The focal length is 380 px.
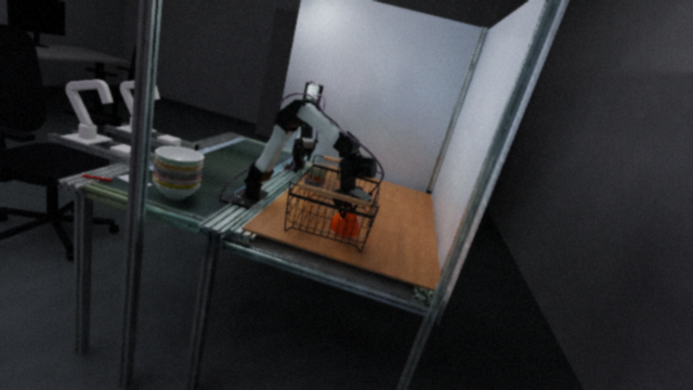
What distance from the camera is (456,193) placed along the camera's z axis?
1.54m

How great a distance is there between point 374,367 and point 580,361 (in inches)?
50.99

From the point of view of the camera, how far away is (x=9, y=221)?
7.394ft

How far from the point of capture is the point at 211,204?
1413mm

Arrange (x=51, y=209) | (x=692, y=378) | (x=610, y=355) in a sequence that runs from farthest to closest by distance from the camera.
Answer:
(x=51, y=209) → (x=610, y=355) → (x=692, y=378)

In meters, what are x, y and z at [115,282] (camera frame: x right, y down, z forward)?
(-1.226, 0.462, 1.996)

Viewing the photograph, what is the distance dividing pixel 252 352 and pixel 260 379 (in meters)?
0.16

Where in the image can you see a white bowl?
(178, 193)

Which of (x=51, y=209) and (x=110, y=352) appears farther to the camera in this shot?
(x=51, y=209)

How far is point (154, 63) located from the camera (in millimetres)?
1078

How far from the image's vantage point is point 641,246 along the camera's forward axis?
2010mm

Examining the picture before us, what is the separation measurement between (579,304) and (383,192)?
1.50 m

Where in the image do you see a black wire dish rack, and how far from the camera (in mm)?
[370,217], 1266 mm

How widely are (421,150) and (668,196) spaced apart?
1.27m

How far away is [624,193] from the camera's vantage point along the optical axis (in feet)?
7.51

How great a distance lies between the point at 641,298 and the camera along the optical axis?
190.1 cm

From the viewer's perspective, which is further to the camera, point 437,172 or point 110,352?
point 437,172

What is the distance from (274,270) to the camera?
247.0 cm

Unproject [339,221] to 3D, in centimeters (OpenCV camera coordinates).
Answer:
(-2.5, 9.5, 134.3)
